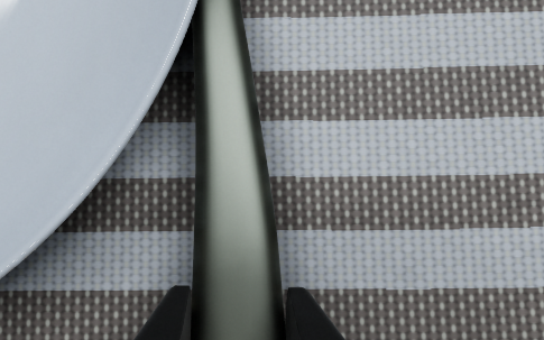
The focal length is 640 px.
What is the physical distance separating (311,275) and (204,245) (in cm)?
3.0

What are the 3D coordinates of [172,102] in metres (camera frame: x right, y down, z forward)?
(-0.021, -0.014, 0.135)

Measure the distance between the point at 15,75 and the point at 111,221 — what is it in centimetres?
3.6

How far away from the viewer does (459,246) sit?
0.134m

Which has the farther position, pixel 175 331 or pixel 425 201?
pixel 425 201

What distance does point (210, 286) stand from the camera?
10.9cm

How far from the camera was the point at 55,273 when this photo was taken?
0.130m

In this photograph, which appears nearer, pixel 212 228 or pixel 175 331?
pixel 175 331

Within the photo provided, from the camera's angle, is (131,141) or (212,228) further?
(131,141)

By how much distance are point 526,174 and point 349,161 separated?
3.6 centimetres

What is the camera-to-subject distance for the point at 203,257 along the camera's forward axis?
4.36 inches

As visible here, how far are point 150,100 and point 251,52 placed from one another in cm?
3.3

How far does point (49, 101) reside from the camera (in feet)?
0.402

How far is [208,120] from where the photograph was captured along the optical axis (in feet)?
0.378

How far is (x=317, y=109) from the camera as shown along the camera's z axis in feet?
0.446

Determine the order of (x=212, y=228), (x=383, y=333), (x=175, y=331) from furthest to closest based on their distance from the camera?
(x=383, y=333) → (x=212, y=228) → (x=175, y=331)

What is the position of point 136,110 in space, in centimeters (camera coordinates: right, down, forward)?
(-2.4, -1.0, 11.1)

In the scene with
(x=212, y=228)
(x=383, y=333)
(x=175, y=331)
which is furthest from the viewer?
(x=383, y=333)

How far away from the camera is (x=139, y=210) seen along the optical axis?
13.2cm

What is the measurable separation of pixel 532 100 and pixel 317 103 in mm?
44

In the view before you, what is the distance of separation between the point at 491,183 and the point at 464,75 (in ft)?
0.076

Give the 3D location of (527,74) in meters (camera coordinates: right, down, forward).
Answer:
(0.053, -0.020, 0.139)

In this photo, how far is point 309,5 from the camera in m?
0.139
